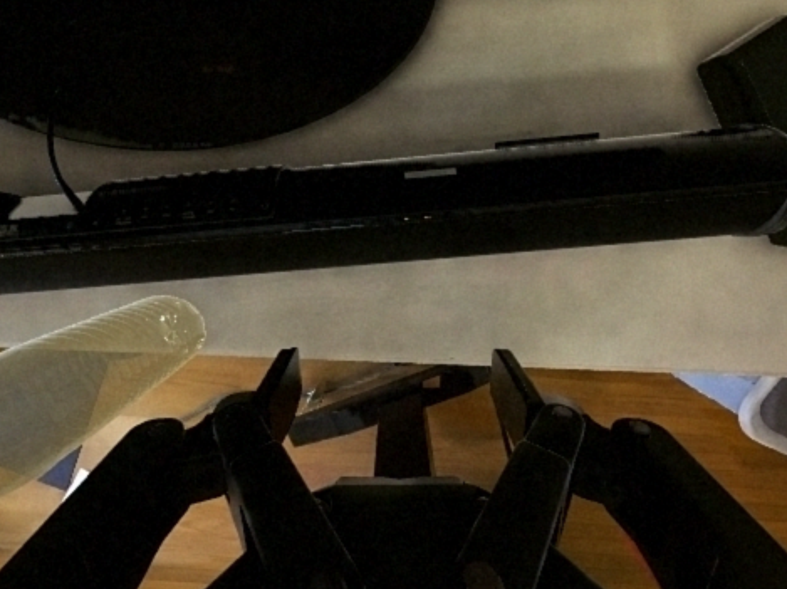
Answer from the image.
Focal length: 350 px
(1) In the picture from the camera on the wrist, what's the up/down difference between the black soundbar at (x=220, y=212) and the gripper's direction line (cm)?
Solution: Nudge it 5.8 centimetres up.
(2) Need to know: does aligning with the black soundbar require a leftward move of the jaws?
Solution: Yes
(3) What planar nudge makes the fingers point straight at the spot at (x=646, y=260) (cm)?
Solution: 20.8 centimetres right and 0.9 centimetres up in the gripper's own frame.
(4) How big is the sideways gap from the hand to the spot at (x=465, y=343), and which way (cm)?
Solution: 6.3 centimetres right, more or less.
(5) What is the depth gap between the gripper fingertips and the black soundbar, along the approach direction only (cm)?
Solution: Around 5.9 centimetres to go.
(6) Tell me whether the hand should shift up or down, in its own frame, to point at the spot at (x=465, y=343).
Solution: For pointing at the spot at (x=465, y=343), the required vertical shift in the gripper's own frame is down.
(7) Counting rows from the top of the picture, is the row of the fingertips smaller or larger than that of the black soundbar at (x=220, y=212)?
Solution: The row number is larger for the fingertips.
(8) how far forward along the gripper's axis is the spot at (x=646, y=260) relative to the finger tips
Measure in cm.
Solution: 13.7 centimetres along the approach axis.
